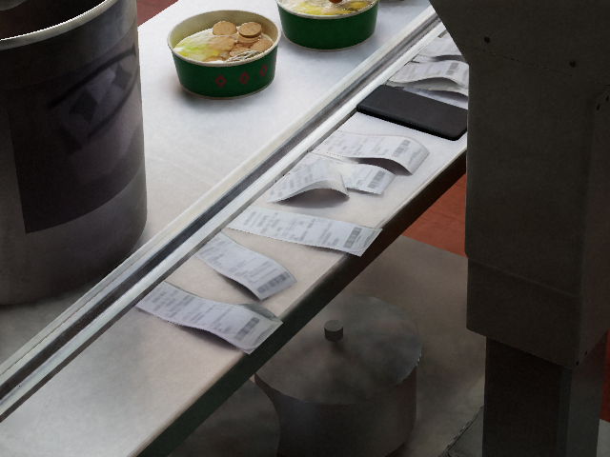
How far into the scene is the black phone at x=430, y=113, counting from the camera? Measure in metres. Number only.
2.23
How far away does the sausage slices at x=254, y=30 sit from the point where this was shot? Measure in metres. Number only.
2.34
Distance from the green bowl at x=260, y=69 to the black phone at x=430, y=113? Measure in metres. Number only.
0.25
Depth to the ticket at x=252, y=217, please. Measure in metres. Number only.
2.05
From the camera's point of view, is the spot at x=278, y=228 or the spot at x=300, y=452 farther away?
spot at x=300, y=452
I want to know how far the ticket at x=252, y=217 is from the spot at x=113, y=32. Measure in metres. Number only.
0.35
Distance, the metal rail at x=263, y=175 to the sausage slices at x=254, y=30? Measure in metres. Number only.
0.31
